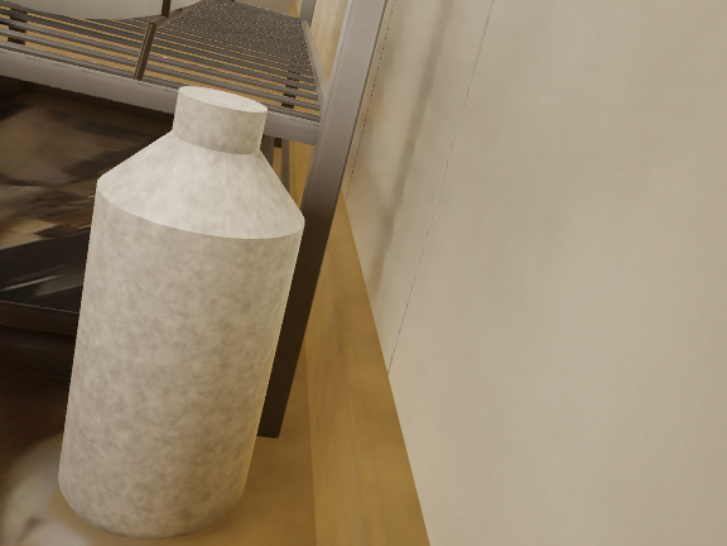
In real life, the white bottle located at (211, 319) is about 12 cm long.
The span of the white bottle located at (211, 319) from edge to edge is 6 cm.
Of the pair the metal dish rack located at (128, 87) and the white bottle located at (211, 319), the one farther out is the metal dish rack.
